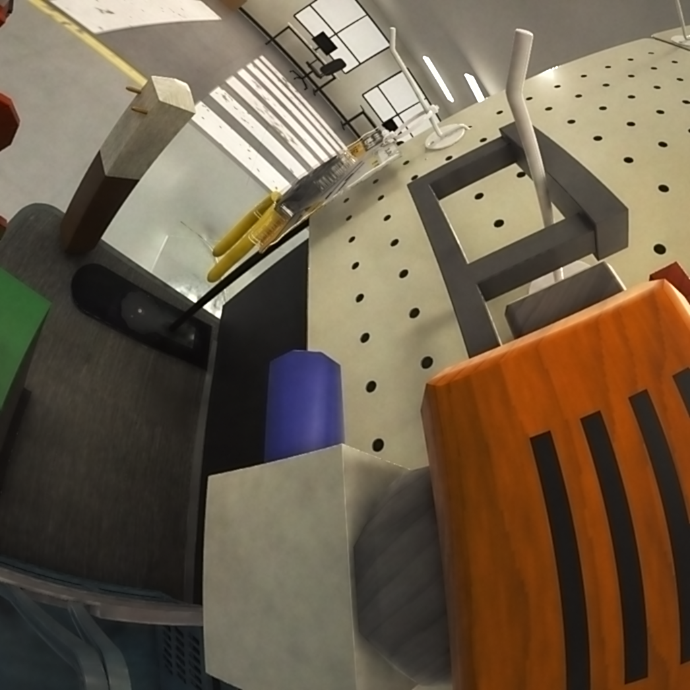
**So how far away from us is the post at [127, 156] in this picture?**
Depth: 24.4 cm.

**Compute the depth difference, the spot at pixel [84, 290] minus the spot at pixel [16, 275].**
It's 7.5 cm deeper.

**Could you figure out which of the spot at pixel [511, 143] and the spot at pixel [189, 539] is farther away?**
The more distant is the spot at pixel [189, 539].

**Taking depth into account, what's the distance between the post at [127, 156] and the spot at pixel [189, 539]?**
~40.7 cm

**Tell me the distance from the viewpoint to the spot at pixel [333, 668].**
It's 3.6 cm away.

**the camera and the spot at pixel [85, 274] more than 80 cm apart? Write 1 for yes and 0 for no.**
0

